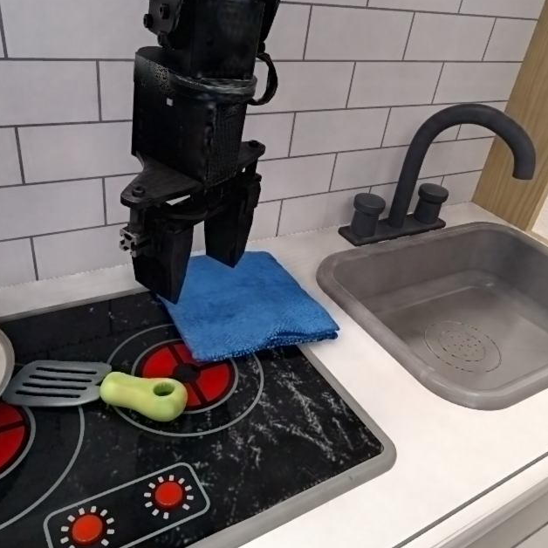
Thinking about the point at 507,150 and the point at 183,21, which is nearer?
the point at 183,21

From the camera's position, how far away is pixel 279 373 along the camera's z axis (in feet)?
1.04

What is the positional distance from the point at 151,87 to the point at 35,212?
152 millimetres

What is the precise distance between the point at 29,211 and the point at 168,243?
15.0 cm

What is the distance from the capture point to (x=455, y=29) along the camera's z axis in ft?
1.45

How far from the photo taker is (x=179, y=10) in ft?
0.66

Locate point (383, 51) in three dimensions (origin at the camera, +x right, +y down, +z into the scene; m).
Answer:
(0.086, -0.174, 0.416)

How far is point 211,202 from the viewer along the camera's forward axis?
0.872 feet

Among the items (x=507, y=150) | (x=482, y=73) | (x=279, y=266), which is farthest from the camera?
(x=507, y=150)

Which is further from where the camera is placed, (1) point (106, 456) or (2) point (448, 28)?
(2) point (448, 28)

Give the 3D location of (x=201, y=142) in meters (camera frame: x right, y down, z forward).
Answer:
(-0.032, -0.057, 0.231)

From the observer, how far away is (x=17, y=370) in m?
0.29

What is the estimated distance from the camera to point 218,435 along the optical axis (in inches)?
10.74

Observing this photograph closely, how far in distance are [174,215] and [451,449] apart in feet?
0.64

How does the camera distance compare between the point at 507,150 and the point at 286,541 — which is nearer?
the point at 286,541

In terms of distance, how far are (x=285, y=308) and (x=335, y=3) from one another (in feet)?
0.71

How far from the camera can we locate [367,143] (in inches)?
18.10

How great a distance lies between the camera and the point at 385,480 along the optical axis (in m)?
0.27

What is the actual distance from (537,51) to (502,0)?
7.1 cm

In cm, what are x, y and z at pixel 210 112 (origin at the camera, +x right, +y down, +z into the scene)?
(-2.7, -6.8, 22.2)

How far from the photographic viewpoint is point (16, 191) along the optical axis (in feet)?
1.07

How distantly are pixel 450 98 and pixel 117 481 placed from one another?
0.42 meters

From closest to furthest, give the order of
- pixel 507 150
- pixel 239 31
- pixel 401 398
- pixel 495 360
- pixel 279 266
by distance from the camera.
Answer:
pixel 239 31 < pixel 401 398 < pixel 279 266 < pixel 495 360 < pixel 507 150
